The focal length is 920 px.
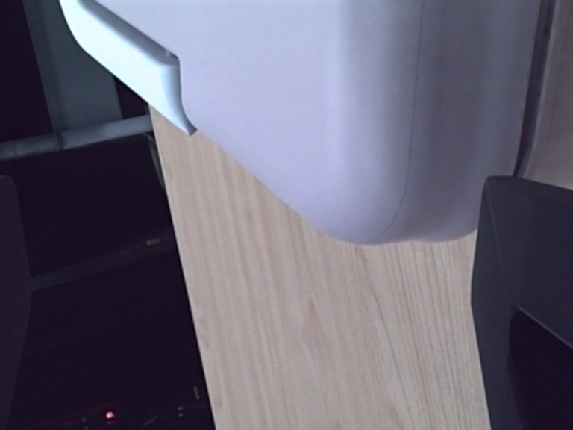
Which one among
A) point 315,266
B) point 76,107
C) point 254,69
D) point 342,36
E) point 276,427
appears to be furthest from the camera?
point 76,107

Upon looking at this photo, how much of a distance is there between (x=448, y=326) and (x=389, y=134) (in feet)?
0.884

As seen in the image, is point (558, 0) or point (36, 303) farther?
point (36, 303)

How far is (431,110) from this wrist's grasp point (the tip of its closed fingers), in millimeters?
50

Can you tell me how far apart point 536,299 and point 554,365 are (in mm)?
10

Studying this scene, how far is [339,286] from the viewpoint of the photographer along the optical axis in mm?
464

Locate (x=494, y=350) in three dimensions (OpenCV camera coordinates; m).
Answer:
(0.019, 0.012, 0.083)

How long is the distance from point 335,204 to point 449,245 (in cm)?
24.0

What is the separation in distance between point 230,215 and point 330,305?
0.112 metres

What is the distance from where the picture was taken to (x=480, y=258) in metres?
0.089

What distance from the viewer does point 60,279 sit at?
76.11 inches

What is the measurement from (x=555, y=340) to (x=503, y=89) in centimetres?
6.2

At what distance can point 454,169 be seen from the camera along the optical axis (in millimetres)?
138

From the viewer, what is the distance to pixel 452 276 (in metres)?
0.379

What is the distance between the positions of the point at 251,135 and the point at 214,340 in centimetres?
48.6

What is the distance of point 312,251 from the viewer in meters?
0.480

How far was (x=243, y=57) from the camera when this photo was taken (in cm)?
15.7

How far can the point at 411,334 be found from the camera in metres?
0.416

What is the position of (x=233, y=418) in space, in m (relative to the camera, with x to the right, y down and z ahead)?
(-0.037, 0.141, 0.639)

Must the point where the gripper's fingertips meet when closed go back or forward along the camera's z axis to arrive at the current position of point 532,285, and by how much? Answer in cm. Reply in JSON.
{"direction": "back", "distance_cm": 2.0}

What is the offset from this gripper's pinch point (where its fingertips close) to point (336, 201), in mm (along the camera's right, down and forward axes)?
(11, -4, 52)

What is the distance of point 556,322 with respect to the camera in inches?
2.61

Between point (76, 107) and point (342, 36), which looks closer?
point (342, 36)

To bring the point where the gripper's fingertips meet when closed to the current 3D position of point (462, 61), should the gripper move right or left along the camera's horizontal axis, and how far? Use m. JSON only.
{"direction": "right", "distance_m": 0.028}

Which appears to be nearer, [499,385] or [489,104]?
[499,385]

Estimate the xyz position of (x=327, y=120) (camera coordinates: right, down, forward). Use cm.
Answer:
(0.6, -1.4, 13.7)

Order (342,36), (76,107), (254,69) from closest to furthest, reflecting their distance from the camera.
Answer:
(342,36) → (254,69) → (76,107)
